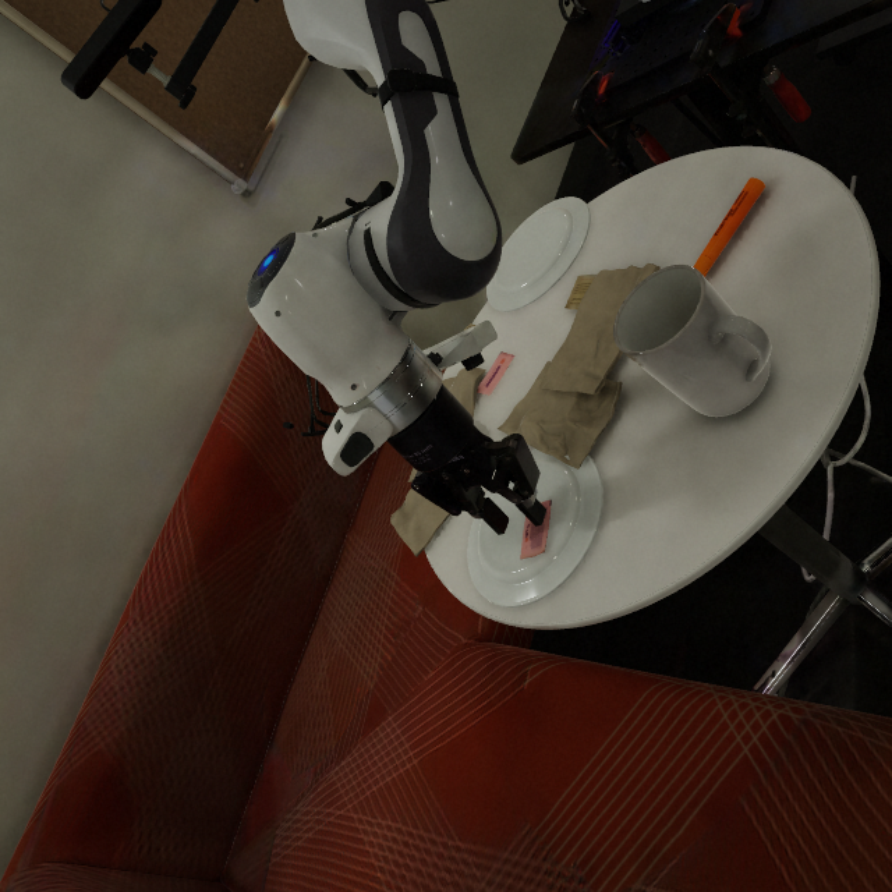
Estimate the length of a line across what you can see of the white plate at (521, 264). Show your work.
Actual size ~ 19.0 cm
Edges: (489, 303), (587, 204)
Size in pixels = sqrt((587 - 489)**2 + (303 - 204)**2) = 139 px
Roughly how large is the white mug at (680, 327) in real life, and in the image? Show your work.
Actual size ~ 14.5 cm
Edges: (633, 288), (759, 393)
Size in pixels = sqrt((759 - 633)**2 + (393 - 288)**2) = 164 px
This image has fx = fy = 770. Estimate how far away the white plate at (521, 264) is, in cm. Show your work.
Distance = focal length * actual size / size in pixels = 770 * 19.0 / 139 = 105.3 cm
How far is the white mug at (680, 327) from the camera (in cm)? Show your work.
Distance = focal length * actual size / size in pixels = 770 * 14.5 / 164 = 68.1 cm
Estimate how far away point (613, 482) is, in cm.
77.7
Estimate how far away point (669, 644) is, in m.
1.519
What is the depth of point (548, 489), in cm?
82.0
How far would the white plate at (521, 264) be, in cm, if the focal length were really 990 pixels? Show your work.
Distance = focal length * actual size / size in pixels = 990 * 19.0 / 139 = 135.3 cm
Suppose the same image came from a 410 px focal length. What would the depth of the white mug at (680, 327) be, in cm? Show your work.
Distance = focal length * actual size / size in pixels = 410 * 14.5 / 164 = 36.2 cm
